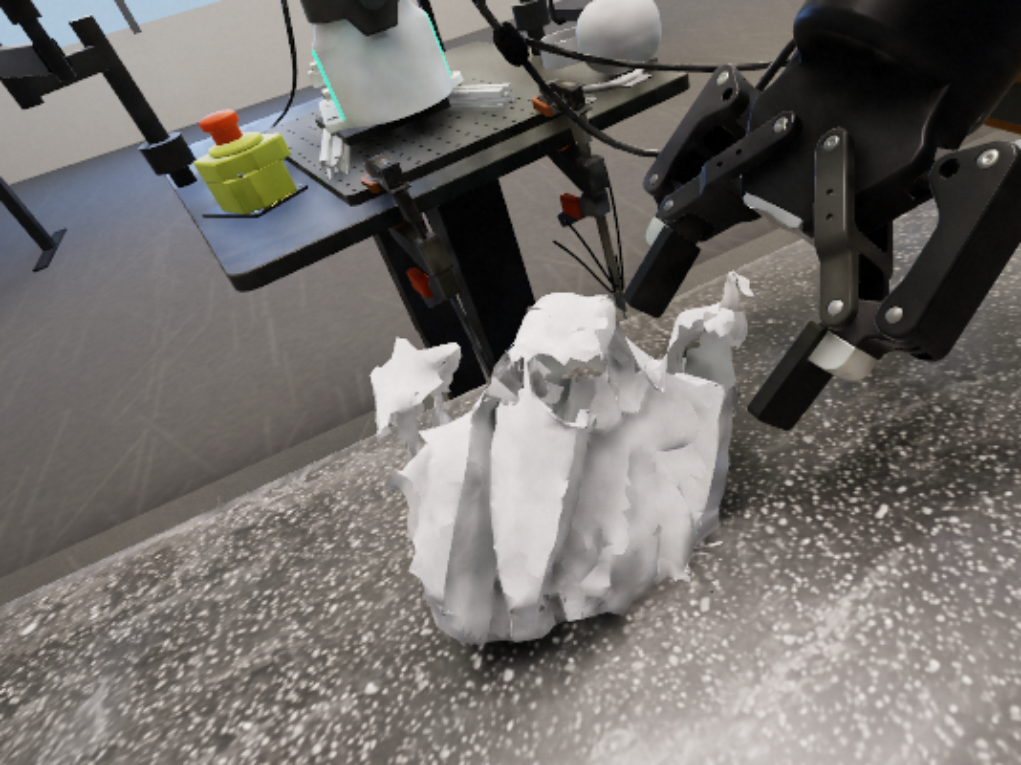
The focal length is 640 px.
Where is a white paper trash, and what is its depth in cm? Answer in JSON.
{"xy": [499, 561], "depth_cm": 18.7}
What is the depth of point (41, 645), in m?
0.264
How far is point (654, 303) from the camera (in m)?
0.289
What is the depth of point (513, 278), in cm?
89.6
